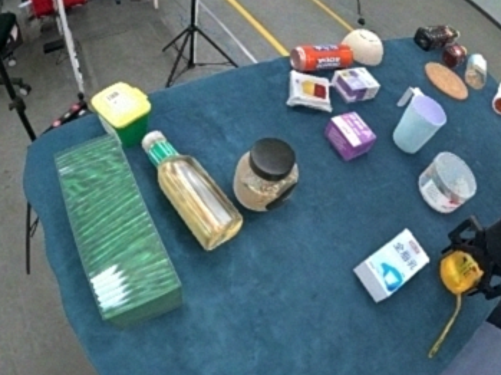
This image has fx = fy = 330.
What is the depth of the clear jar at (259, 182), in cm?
47.3
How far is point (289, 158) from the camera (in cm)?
45.5
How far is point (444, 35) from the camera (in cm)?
87.8
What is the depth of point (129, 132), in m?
0.502
